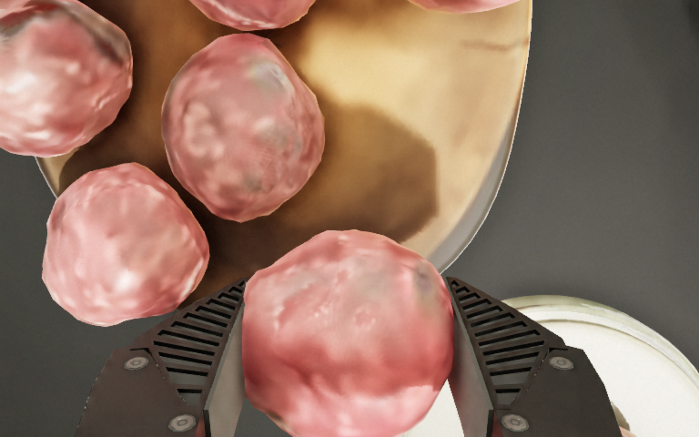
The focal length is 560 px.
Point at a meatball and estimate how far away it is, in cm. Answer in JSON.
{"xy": [351, 308], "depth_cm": 15.1}
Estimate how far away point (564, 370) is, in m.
0.136
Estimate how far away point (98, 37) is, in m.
0.215
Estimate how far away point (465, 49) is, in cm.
22.6
